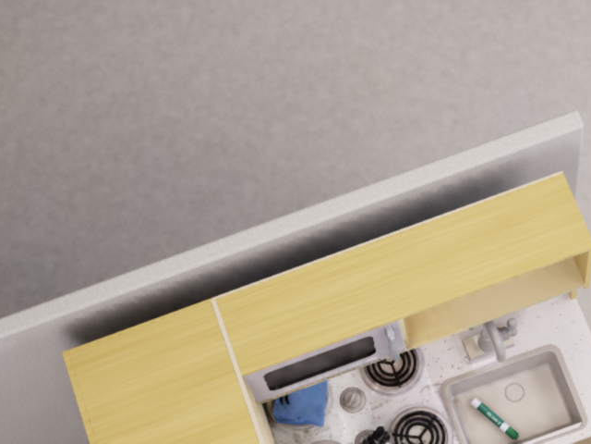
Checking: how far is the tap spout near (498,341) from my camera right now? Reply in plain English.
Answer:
In this image, the depth of the tap spout near (498,341) is roughly 3.51 m.
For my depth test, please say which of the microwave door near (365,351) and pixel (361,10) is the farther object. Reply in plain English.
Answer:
Ranking the microwave door near (365,351) and pixel (361,10) by depth, the farther comes out as pixel (361,10).
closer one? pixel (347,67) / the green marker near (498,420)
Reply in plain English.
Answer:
Of the two, pixel (347,67) and the green marker near (498,420), the one nearest the camera is the green marker near (498,420).
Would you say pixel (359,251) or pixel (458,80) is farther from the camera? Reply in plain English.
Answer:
Of pixel (359,251) and pixel (458,80), the camera is farther from pixel (458,80).
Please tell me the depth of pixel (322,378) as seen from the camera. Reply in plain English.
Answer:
Looking through the camera, pixel (322,378) is about 3.47 m away.
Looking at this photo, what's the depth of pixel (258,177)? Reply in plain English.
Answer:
Pixel (258,177) is at a depth of 4.55 m.
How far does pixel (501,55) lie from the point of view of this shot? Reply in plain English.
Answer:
The scene depth at pixel (501,55) is 4.59 m.
